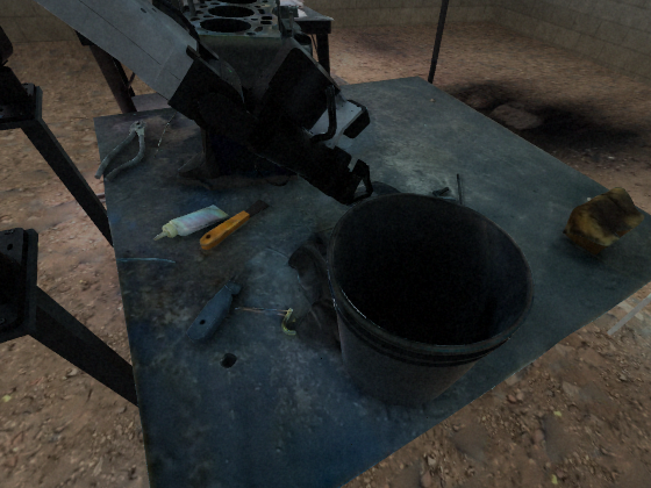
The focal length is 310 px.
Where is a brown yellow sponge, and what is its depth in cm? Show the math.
Pixel: (613, 221)
Endpoints: (573, 241), (631, 198)
Size in the image = sqrt((631 - 573)**2 + (241 - 198)**2) = 72 px
Actual size ~ 13.6 cm
Depth = focal length * actual size / size in the image = 310 * 13.6 / 72 = 58.6 cm
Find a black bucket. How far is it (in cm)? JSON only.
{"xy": [443, 300], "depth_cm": 42.5}
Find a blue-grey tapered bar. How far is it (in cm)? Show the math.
Pixel: (222, 306)
Endpoints: (193, 342), (235, 282)
Size in the image = sqrt((235 - 193)**2 + (342 - 282)**2) = 73 px
Actual size ~ 10.4 cm
Depth = focal length * actual size / size in the image = 310 * 10.4 / 73 = 44.2 cm
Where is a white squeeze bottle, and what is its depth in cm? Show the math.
Pixel: (208, 217)
Endpoints: (175, 228), (223, 211)
Size in the image = sqrt((223 - 175)**2 + (228 - 211)**2) = 51 px
Actual size ~ 9.1 cm
Depth = focal length * actual size / size in the image = 310 * 9.1 / 51 = 55.3 cm
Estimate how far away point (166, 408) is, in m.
0.356
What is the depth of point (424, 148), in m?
0.788
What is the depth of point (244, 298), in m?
0.459
